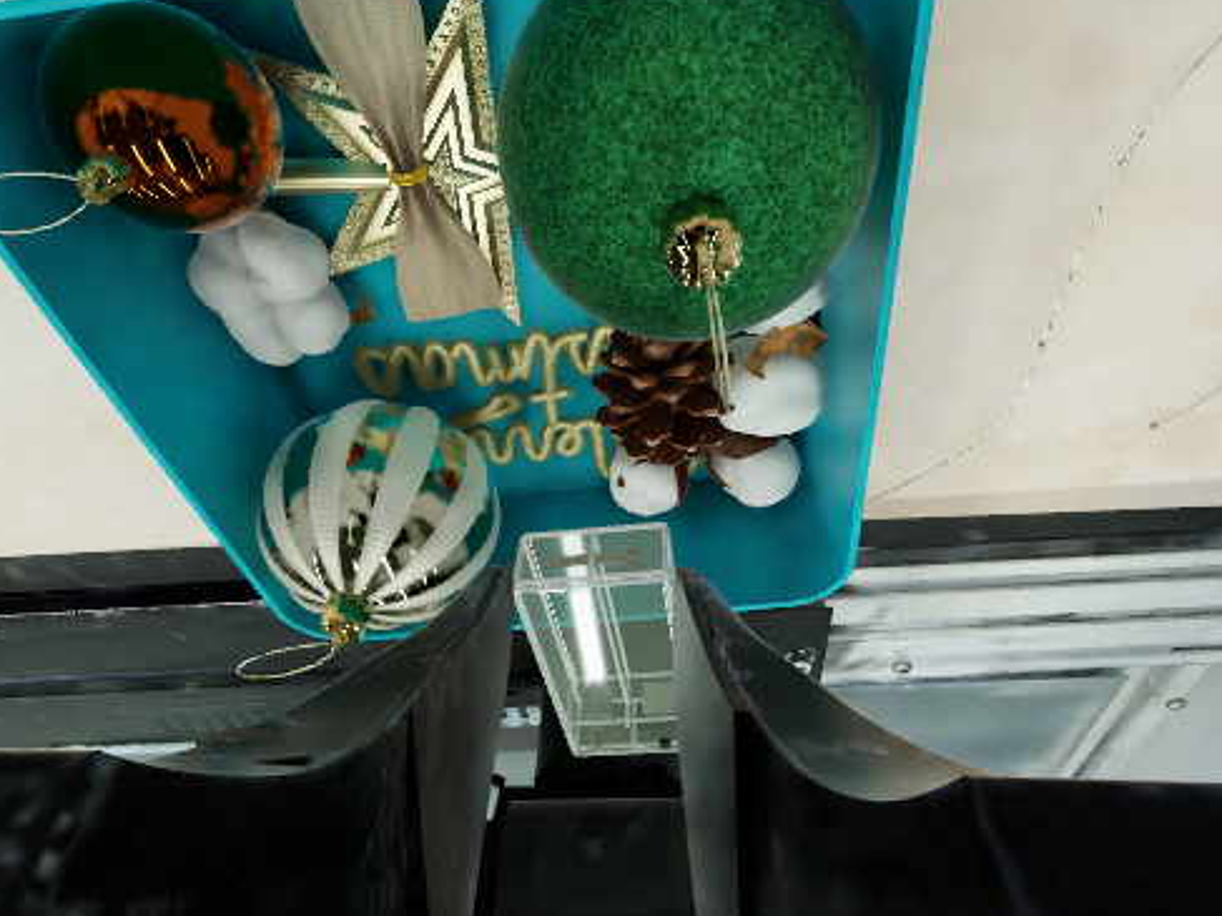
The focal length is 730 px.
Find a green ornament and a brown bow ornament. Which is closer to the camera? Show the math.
Green ornament: pixel (676, 63), depth ≈ 11.4 cm
Brown bow ornament: pixel (362, 28), depth ≈ 16.0 cm
Comparison: 11.4 < 16.0
Answer: green ornament
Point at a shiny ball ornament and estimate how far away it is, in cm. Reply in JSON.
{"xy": [196, 159], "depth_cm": 15.0}
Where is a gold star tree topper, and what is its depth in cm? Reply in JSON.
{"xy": [465, 156], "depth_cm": 18.5}
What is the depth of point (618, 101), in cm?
11.7
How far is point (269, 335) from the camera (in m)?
0.206
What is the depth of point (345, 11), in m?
0.159
